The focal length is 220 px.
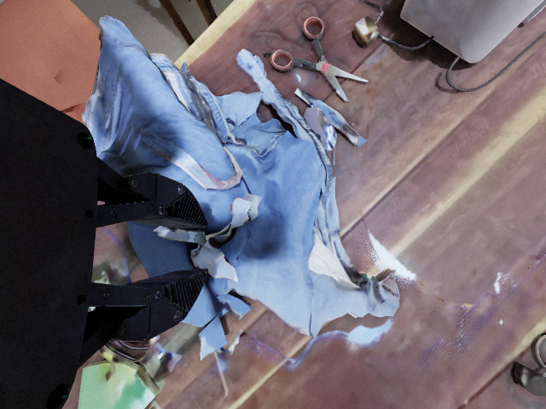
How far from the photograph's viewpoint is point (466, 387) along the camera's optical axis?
0.251 meters

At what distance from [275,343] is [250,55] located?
39.9cm

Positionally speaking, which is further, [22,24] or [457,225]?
[22,24]

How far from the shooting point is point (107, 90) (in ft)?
1.008

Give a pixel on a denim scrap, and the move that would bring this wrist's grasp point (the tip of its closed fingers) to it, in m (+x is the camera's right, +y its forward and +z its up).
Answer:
(246, 214), offset (0.038, 0.054, 0.026)

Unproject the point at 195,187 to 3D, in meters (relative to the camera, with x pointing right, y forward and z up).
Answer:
(-0.084, 0.244, 0.018)

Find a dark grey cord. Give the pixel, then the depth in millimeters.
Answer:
[447, 77], 268 millimeters

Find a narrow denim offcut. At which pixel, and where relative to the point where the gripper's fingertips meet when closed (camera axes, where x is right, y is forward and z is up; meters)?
(337, 123), offset (0.151, 0.107, 0.143)

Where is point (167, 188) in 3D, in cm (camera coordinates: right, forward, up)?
(-6.3, 13.4, 0.9)

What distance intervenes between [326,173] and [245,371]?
272mm

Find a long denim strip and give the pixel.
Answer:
[324,206]

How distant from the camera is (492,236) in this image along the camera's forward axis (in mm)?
262

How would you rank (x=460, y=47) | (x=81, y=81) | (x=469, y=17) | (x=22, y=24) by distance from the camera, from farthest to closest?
(x=22, y=24)
(x=81, y=81)
(x=460, y=47)
(x=469, y=17)

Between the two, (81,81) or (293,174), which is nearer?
(293,174)

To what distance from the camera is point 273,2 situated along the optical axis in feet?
1.097

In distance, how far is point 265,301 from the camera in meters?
0.248

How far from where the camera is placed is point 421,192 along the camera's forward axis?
10.95 inches

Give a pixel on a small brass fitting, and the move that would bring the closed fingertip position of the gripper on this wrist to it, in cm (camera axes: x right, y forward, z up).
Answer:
[361,27], offset (18.1, 10.3, 26.7)

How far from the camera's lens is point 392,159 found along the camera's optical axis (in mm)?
287

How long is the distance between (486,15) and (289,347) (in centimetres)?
41.5

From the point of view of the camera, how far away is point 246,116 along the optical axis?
30.7cm

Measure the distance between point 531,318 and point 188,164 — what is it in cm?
41.3
